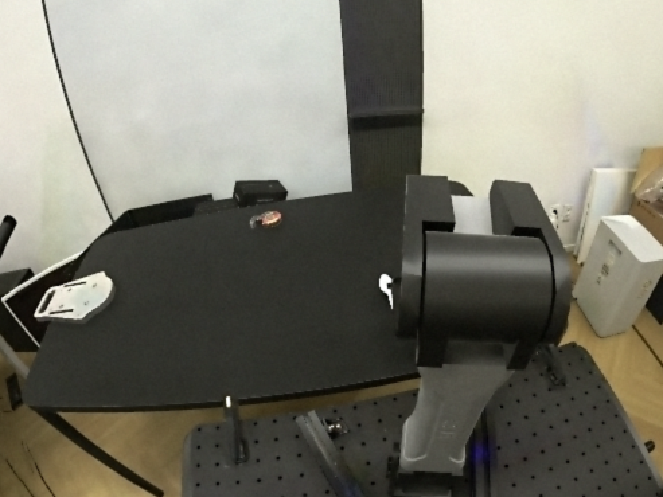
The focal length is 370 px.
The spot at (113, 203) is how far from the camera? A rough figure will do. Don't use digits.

one hundred fifty-five centimetres

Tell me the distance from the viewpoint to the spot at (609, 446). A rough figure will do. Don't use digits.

thirty-seven centimetres

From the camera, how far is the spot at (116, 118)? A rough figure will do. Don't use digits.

one hundred thirty-one centimetres

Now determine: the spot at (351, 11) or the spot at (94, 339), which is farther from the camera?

the spot at (351, 11)

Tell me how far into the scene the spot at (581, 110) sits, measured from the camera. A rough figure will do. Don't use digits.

one hundred forty-two centimetres

